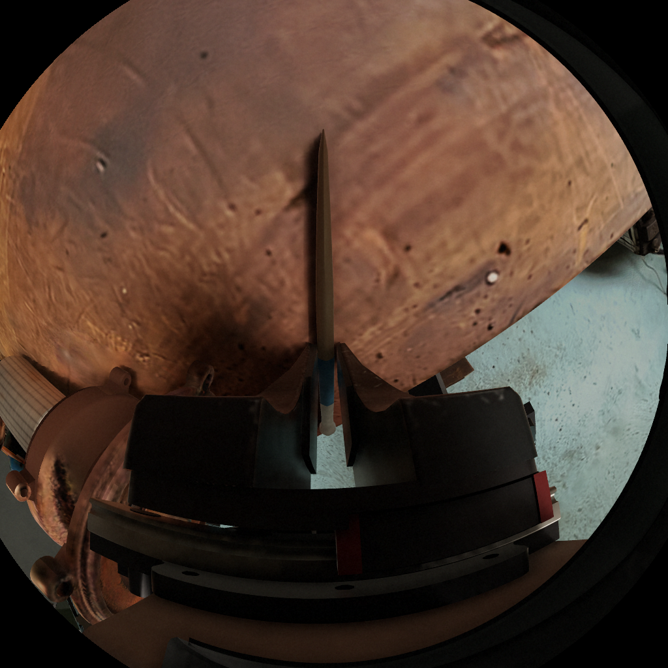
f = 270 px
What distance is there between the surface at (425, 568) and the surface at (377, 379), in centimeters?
roughly 7 cm

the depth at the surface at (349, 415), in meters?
I'd say 0.08 m.

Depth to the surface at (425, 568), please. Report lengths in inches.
Estimated at 1 in.

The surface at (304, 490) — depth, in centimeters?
Around 3 cm.

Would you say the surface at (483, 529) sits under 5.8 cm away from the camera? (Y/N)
Y.

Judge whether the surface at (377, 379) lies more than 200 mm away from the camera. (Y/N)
N.

